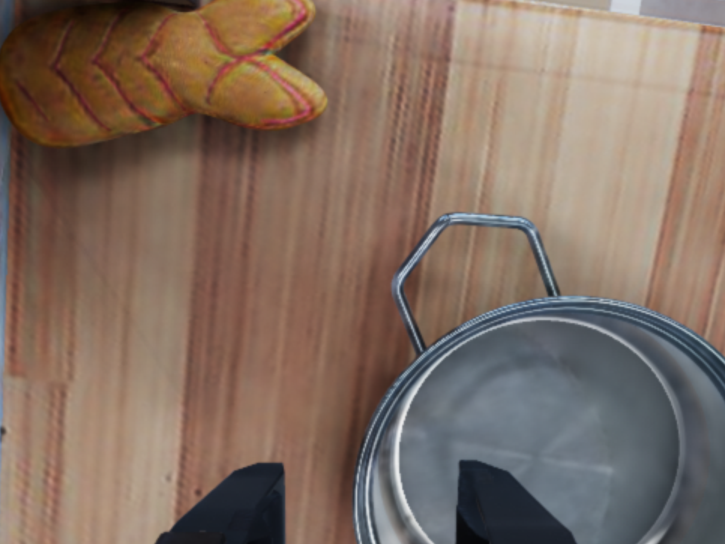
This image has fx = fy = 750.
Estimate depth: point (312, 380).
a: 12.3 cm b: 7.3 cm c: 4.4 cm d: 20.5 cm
d: 20.5 cm
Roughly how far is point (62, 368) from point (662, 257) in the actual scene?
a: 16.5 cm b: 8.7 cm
a: 16.5 cm
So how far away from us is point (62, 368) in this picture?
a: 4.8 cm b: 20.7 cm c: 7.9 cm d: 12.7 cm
b: 20.7 cm
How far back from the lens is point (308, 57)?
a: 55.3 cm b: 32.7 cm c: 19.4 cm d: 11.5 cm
c: 19.4 cm
